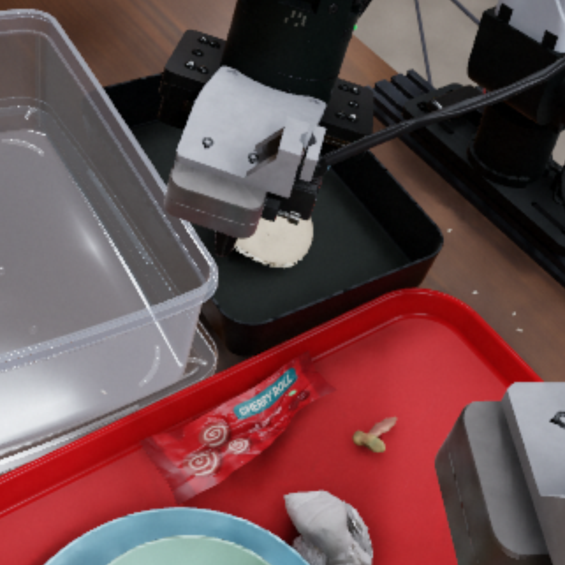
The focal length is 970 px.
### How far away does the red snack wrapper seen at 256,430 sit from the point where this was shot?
61.6 cm

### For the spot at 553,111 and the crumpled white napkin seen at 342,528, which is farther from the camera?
the spot at 553,111

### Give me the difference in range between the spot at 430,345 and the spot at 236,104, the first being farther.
26.8 cm

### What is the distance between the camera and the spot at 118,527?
55.3 cm

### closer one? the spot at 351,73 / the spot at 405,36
the spot at 351,73

